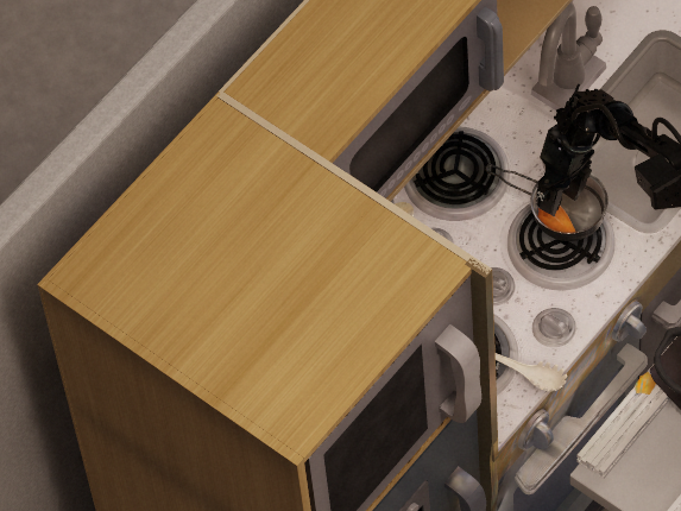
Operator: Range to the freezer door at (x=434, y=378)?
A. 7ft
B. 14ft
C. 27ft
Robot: B
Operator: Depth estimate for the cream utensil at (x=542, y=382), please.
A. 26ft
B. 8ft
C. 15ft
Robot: C
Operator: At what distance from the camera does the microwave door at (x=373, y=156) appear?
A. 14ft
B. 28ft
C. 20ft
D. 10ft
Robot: A
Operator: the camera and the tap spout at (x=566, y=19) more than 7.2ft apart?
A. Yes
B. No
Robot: A
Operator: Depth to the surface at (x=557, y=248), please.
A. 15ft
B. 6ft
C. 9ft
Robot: A
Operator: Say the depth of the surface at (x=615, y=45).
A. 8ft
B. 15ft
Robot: B
